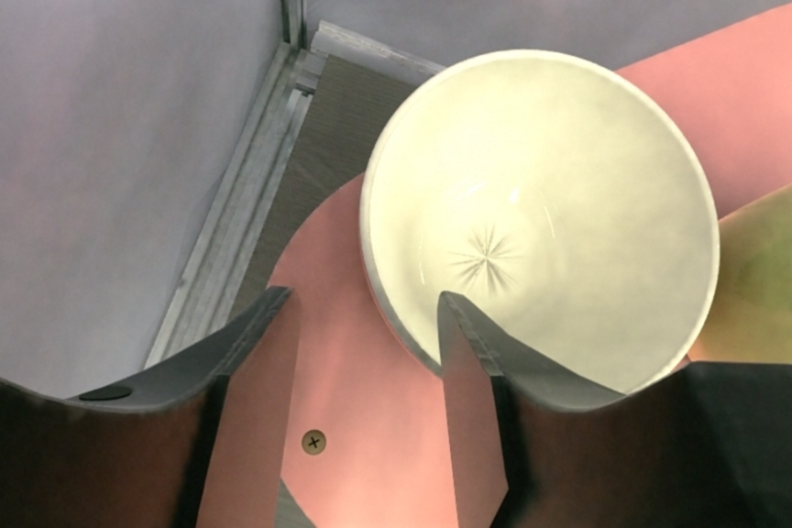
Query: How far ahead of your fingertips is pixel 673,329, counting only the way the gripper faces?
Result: About 0.007 m.
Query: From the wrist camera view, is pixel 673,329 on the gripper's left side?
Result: No.
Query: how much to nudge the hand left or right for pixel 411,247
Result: 0.014 m right.
